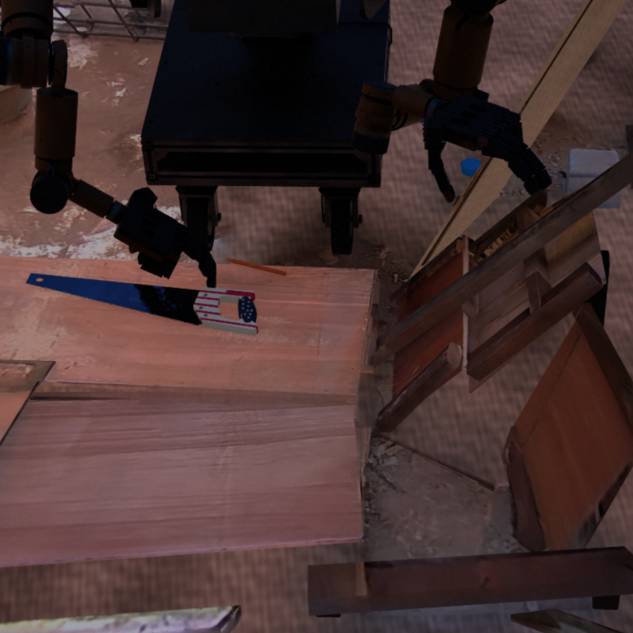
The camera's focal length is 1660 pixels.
From the hand saw at (x=133, y=297) to the surface at (x=48, y=168) it is 0.40 meters.
The z-distance from the camera to the brown wooden beam at (x=508, y=575) is 3.15 meters.
Along the camera's viewing axis, the hand saw at (x=133, y=297) is 3.70 meters out.
distance from the surface at (x=193, y=462) to the brown wooden beam at (x=508, y=575) is roughly 0.66 meters
The actual distance between the light tan wooden board at (x=540, y=101) and the surface at (x=574, y=457) is close to 0.78 meters.
